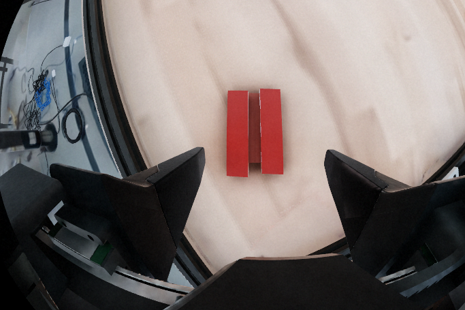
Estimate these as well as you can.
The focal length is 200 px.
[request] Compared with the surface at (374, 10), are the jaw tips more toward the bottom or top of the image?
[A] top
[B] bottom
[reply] B
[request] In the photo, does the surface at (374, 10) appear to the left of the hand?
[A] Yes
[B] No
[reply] B
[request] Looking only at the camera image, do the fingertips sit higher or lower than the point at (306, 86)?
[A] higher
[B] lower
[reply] B
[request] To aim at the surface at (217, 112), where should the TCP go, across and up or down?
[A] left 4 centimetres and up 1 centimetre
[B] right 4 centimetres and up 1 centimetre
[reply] A
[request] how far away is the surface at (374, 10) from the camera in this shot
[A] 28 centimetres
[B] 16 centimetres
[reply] B
